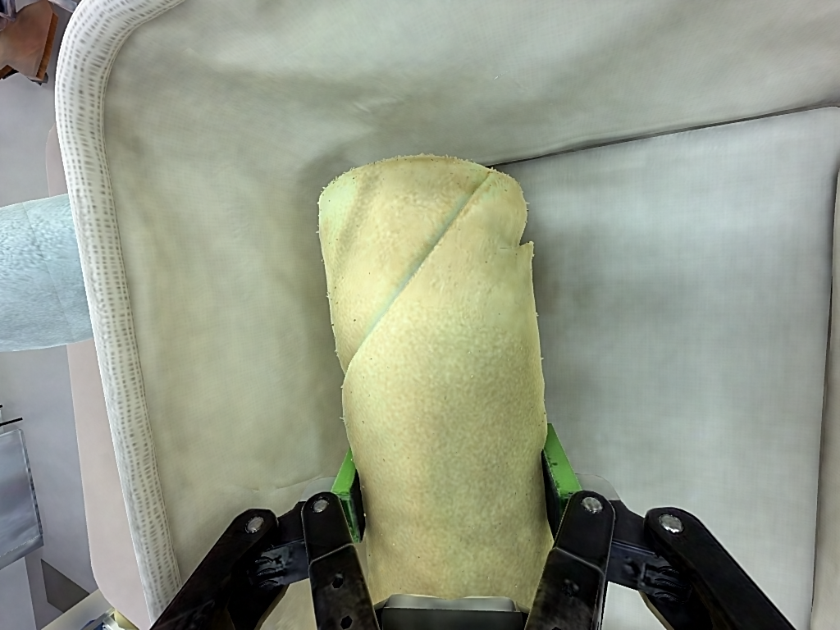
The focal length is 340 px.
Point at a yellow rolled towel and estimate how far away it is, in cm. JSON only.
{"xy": [394, 289], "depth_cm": 10.6}
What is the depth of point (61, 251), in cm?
18.8
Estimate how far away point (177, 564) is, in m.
0.102
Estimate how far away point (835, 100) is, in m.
0.124
